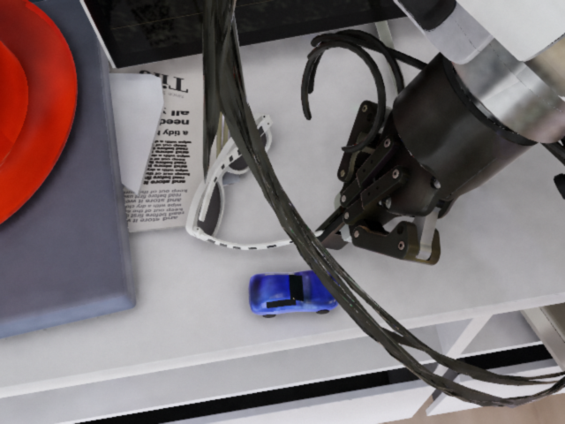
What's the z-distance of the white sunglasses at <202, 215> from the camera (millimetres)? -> Approx. 470 mm
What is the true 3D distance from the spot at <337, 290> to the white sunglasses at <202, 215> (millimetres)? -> Approx. 274 mm
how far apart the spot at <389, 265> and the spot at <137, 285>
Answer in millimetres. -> Approx. 199 mm
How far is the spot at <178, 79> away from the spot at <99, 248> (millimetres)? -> Approx. 184 mm
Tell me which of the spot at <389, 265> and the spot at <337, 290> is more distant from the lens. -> The spot at <389, 265>
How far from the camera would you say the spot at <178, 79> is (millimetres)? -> Approx. 576 mm
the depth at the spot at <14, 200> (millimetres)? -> Approx. 494 mm
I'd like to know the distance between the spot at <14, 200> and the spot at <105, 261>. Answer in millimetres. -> Approx. 93 mm
